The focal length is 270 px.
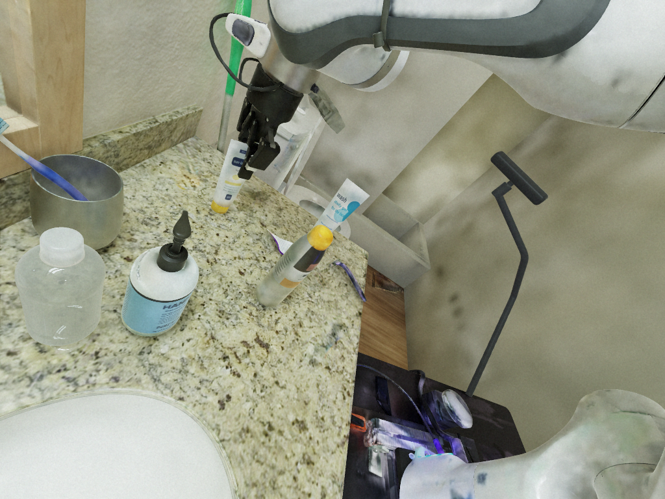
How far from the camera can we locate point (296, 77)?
36.0 centimetres

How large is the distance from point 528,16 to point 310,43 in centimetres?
16.0

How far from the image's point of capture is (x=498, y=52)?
0.189m

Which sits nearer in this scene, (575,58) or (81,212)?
(575,58)

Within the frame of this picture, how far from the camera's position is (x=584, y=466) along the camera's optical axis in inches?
13.06

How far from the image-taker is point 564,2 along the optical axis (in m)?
0.162

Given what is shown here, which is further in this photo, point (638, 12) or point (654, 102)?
point (654, 102)

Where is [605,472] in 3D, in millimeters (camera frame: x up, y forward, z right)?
(-254, 305, 310)

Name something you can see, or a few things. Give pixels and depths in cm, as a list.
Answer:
- white squeeze tube (347,201): 57.4 cm
- blue soap bottle (158,298): 28.7 cm
- spray can (291,276): 42.3 cm
- clear bottle (43,295): 22.7 cm
- green handled stick (226,113): 62.8 cm

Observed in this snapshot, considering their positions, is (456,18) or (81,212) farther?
(81,212)

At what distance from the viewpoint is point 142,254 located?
293 millimetres

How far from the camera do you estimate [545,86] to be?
0.205 meters

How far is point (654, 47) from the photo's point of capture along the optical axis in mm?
168

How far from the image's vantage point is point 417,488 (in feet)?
1.514

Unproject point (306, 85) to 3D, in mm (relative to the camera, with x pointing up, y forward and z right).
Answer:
(230, 376, -37)

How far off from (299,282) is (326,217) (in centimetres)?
20.8

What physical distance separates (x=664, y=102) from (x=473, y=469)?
0.508 metres

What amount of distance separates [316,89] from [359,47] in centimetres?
17.1
